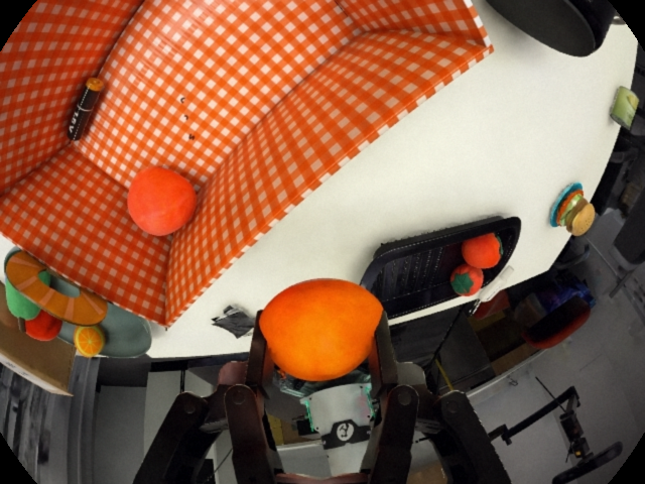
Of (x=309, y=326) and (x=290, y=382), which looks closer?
(x=309, y=326)

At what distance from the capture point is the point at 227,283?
0.285 metres

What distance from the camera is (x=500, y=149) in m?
0.226

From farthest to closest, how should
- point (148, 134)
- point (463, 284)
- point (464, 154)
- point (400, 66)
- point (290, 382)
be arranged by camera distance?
point (290, 382), point (463, 284), point (464, 154), point (148, 134), point (400, 66)

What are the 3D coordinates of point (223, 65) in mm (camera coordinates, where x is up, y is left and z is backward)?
(114, 64, -131)

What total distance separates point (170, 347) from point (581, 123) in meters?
0.748

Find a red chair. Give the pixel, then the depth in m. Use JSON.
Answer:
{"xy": [567, 316], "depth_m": 0.826}

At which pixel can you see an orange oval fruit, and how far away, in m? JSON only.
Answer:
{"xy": [303, 319], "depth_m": 0.091}

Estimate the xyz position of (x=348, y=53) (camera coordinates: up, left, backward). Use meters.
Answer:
(0.114, -0.016, -0.127)

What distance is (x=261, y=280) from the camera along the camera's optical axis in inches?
11.49

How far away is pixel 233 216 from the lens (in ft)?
0.444

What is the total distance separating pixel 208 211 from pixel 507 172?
0.321 metres

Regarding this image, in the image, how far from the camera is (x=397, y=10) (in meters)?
0.090

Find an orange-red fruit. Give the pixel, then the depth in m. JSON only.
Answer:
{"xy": [165, 210], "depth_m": 0.145}

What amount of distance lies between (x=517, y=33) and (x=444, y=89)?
0.111 m

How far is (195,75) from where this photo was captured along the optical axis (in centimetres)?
13.0

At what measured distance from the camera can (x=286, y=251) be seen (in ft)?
0.880

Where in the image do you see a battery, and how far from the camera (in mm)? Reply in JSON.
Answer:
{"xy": [95, 84], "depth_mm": 102}

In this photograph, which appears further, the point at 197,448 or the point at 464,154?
the point at 464,154

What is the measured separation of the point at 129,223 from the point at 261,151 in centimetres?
12.2

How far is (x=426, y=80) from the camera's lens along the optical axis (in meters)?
0.086
